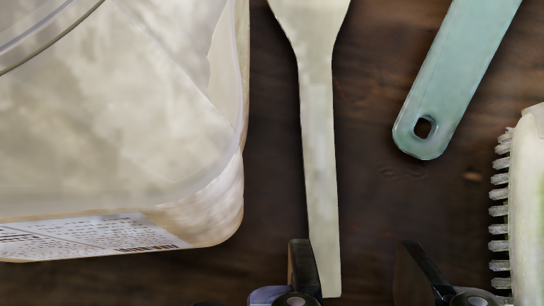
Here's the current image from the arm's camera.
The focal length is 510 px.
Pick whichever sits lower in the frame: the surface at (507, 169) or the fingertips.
the fingertips

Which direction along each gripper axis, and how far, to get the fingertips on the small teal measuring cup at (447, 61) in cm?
4.0 centimeters to the right / 6.4 centimeters up / 3.8 centimeters forward

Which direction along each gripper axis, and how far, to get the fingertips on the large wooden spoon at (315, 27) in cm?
0.8 centimeters to the left / 7.6 centimeters up / 5.5 centimeters forward

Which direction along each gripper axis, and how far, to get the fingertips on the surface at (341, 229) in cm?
0.0 centimeters to the left / 0.3 centimeters up / 2.3 centimeters forward

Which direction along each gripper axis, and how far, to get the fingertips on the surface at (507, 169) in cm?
6.5 centimeters to the right / 2.3 centimeters up / 3.3 centimeters forward

